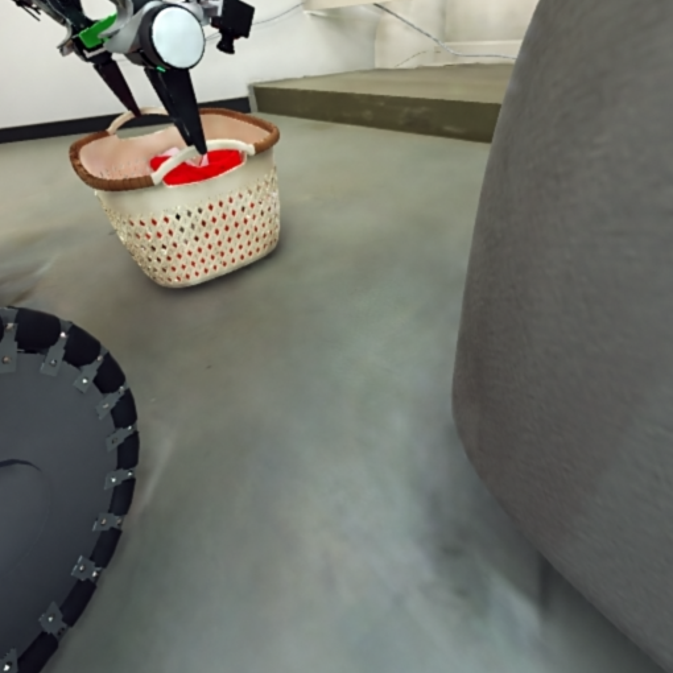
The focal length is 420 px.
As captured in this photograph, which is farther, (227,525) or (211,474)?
(211,474)

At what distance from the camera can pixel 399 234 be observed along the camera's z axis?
22.85 inches

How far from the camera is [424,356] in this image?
0.400 m

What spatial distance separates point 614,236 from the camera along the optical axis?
0.095 meters

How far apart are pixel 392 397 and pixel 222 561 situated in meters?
0.177

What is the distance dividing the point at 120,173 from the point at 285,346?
16.95 inches

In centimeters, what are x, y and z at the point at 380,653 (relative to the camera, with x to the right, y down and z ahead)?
(2.2, 16.7, 23.8)

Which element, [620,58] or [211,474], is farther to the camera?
[211,474]

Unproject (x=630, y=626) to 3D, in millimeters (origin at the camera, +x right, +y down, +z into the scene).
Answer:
(90, 89, 144)

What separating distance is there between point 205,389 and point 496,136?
0.329 metres

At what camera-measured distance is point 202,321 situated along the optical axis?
0.469 meters

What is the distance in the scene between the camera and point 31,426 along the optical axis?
207mm

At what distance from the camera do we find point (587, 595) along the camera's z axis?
0.154m

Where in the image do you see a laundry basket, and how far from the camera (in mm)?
[93,157], 570 mm

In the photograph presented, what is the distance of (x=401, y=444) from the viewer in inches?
13.09

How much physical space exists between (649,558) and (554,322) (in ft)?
0.225

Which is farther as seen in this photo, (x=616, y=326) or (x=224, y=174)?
(x=224, y=174)

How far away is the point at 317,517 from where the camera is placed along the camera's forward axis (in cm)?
29.4
